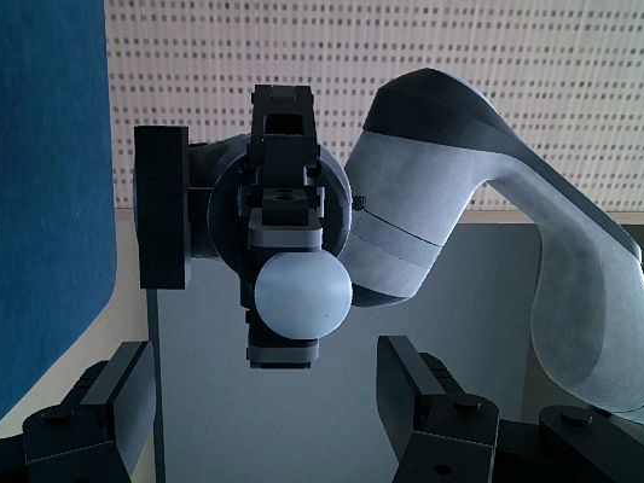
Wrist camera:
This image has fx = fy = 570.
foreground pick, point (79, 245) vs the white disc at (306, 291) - the white disc at (306, 291)
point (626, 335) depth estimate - 0.46 meters
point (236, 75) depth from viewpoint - 1.08 meters
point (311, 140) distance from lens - 0.21 meters
